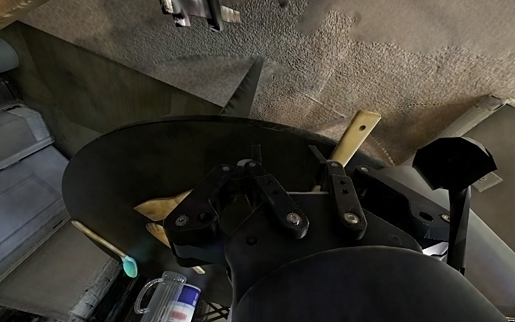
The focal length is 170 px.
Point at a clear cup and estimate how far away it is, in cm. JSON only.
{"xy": [168, 296], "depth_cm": 61.1}
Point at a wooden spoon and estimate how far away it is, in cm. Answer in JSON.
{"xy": [354, 139], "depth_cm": 20.8}
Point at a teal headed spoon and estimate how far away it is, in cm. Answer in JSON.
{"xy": [131, 266], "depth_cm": 65.4}
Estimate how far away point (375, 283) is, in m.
0.035
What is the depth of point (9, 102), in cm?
114.8
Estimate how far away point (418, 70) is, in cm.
77.3
